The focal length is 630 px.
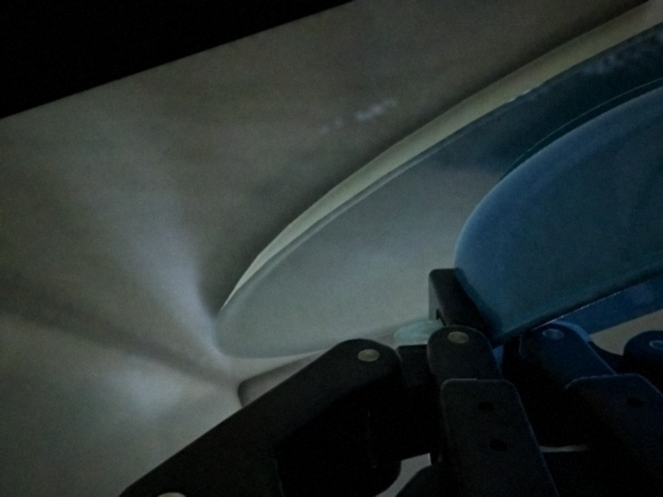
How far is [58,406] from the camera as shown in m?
0.145

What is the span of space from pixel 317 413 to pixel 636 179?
0.231 feet

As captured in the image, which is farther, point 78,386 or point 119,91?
point 78,386

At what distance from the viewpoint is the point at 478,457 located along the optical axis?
0.272 feet

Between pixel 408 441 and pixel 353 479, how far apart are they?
1.3 cm

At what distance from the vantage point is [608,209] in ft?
0.380

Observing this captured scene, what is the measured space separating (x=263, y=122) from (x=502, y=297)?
6.1 centimetres

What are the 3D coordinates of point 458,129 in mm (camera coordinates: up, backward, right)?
(23, -125, 25)

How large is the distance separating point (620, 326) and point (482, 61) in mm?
354

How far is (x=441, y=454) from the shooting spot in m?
0.103

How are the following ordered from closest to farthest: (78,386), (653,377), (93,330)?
1. (653,377)
2. (78,386)
3. (93,330)

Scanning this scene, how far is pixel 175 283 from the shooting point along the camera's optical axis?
180 mm

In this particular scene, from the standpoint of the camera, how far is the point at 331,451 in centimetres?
12.7

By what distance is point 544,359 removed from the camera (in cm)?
11.5

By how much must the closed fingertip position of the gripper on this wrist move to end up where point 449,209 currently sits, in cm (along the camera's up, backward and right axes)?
(2.6, -1.8, 0.1)

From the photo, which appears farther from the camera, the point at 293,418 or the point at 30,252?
the point at 30,252

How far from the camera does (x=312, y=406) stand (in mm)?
104

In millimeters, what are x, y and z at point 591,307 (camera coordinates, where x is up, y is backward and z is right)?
(-19, -208, 85)

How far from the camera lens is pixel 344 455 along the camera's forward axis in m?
0.127

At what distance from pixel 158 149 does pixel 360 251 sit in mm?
97

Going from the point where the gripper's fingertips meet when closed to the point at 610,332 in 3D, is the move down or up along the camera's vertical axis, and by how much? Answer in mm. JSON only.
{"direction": "down", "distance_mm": 41}

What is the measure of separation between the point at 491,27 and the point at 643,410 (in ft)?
0.221

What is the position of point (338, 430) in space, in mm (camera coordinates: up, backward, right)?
(-37, -128, 1)

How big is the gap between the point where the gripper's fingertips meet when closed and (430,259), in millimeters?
76

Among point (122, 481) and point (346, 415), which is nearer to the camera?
point (346, 415)

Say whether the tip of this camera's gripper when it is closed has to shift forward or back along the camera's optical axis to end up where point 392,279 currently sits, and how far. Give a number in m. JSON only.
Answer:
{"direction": "forward", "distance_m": 0.084}

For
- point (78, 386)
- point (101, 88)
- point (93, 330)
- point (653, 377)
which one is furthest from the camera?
point (93, 330)
